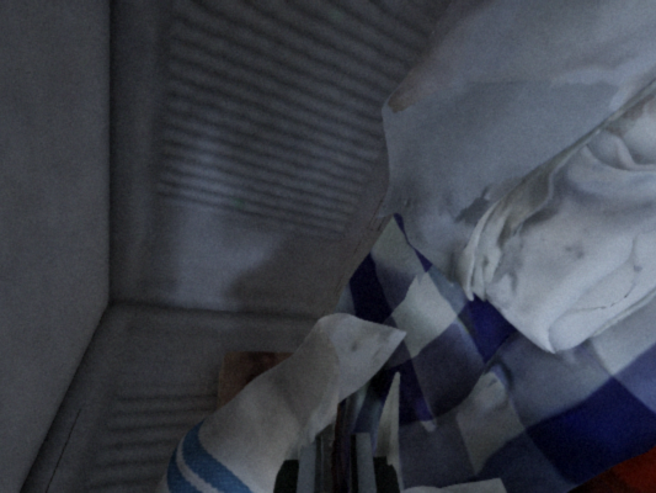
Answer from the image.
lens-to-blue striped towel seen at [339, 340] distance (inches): 6.7
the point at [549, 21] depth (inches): 5.0
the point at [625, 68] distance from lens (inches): 4.4
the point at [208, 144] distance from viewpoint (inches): 9.6
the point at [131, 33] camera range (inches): 7.6
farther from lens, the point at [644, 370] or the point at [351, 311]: point at [351, 311]
